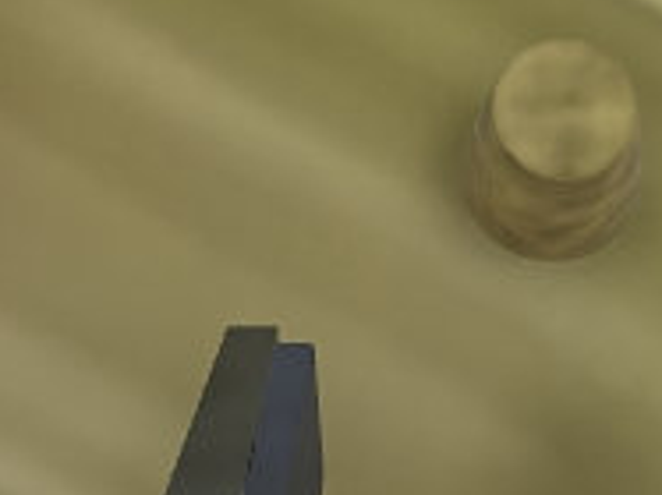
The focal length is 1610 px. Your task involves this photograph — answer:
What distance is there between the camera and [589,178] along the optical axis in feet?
0.55

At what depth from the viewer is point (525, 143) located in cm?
16.7

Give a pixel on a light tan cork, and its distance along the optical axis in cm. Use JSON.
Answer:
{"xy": [561, 175], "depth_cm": 16.6}

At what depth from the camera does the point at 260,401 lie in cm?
12.2

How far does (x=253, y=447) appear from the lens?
118 millimetres

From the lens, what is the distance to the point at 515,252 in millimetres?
201

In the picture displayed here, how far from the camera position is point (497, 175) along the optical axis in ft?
0.58

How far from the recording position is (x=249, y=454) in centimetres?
11.7

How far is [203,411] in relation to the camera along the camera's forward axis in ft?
0.40
